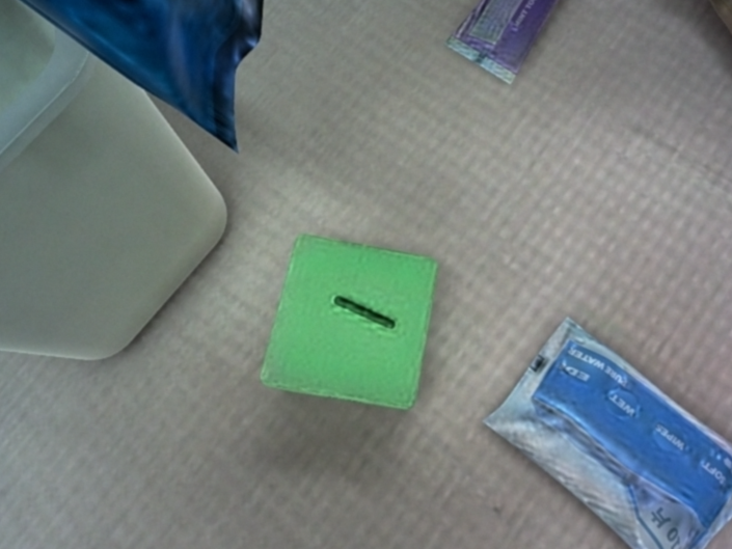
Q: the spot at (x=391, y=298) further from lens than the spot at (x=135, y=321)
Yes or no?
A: no
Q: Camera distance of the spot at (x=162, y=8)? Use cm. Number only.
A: 10.4
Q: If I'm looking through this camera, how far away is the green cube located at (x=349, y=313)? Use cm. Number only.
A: 24.7
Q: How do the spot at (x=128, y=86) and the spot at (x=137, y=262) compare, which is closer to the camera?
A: spot at (x=128, y=86)
